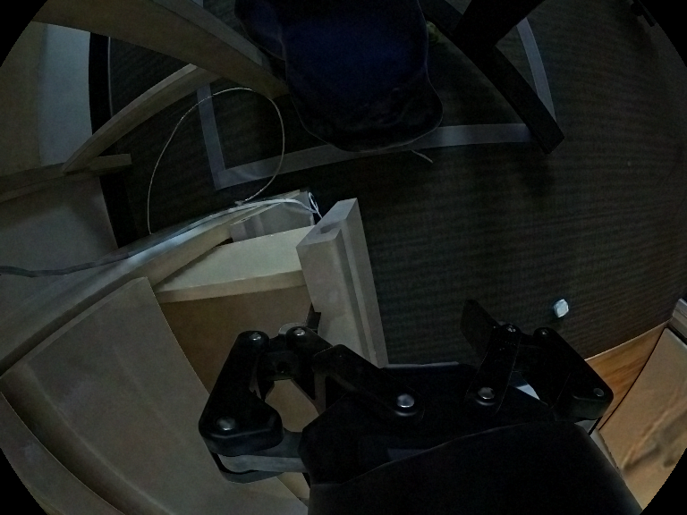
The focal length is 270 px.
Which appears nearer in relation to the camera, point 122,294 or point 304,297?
point 122,294

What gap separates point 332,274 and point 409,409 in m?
0.07

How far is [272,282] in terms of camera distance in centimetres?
14.8

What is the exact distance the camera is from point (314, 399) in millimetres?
100

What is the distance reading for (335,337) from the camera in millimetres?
139

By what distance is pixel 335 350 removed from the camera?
0.299 feet

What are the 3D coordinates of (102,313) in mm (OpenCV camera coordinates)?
(-130, 30, 102)

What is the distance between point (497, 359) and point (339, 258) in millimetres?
81

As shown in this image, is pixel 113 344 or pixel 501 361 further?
pixel 113 344

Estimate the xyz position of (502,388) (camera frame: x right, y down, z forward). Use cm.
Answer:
(4.9, 4.1, 6.7)

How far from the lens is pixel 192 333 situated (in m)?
0.32

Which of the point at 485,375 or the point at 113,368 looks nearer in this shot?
the point at 485,375

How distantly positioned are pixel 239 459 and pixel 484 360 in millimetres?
85

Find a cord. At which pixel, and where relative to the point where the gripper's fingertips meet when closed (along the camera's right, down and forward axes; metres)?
(98, 262), offset (-0.282, -0.025, 0.028)

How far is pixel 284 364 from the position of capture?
10.6 cm

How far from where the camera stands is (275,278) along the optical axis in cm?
14.7

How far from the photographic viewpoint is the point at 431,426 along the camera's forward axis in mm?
63
